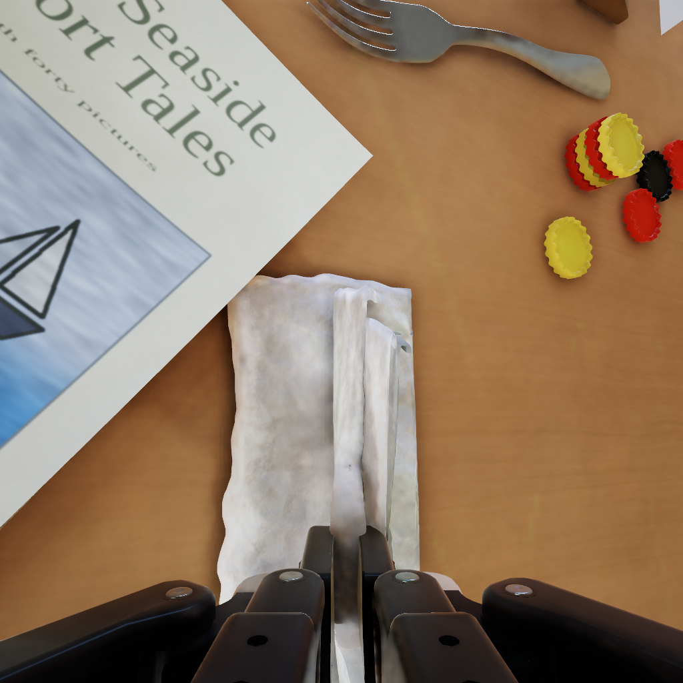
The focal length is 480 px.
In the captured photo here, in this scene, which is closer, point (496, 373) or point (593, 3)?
point (496, 373)

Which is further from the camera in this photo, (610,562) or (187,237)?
(610,562)

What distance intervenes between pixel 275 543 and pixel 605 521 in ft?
0.637

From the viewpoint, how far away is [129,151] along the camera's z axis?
117 millimetres

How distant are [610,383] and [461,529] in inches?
5.12

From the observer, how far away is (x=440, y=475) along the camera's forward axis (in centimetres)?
20.4

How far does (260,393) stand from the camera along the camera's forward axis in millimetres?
159

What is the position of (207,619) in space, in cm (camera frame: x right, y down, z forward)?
(-2.2, 4.5, 7.8)

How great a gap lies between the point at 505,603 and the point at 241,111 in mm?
130

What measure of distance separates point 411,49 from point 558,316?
0.147 m

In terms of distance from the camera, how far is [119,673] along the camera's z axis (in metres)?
0.075

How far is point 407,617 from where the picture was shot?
0.063m

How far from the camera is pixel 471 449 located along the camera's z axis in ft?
0.701

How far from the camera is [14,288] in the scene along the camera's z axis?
10.1cm

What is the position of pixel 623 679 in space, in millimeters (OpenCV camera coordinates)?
(37, 45, 64)

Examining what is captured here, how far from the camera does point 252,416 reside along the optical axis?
0.157 m

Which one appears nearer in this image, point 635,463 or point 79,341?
point 79,341

